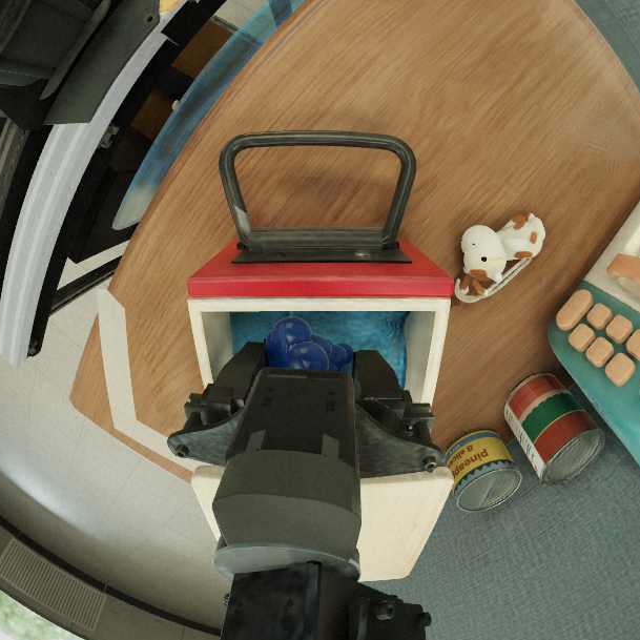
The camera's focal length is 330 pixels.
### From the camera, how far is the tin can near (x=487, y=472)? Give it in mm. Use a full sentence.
The range from the camera to the tin can near (x=487, y=472) is 229 millimetres.

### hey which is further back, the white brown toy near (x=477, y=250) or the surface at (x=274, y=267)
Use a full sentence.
Comparing how far the white brown toy near (x=477, y=250) and the surface at (x=274, y=267) are from the camera, the farther is the white brown toy near (x=477, y=250).

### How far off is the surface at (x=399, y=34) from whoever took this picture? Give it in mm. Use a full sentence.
The surface at (x=399, y=34) has a depth from the camera of 150 millimetres.

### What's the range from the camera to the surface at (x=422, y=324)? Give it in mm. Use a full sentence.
The distance between the lens and the surface at (x=422, y=324) is 155 millimetres.

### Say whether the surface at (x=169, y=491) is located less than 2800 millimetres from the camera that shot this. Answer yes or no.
Yes

